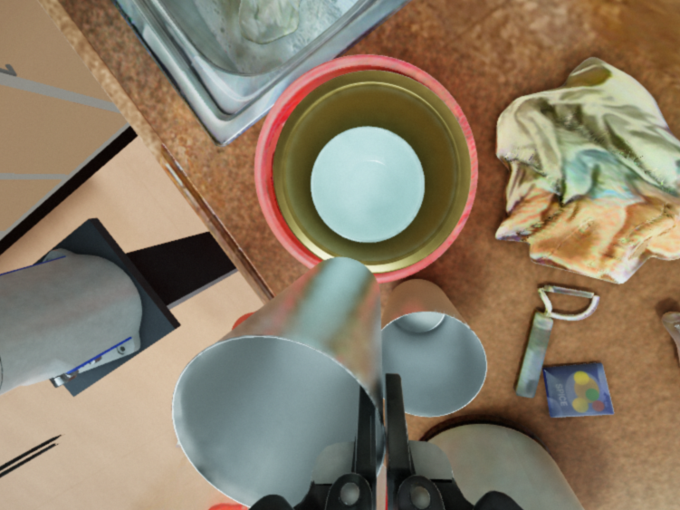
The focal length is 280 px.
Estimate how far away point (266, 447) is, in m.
0.129
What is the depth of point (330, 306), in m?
0.123
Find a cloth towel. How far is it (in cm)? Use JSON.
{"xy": [604, 179], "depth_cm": 29.9}
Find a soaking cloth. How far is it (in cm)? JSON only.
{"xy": [262, 8], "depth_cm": 45.5}
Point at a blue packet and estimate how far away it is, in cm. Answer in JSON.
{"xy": [569, 389], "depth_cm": 38.4}
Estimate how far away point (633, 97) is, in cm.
29.5
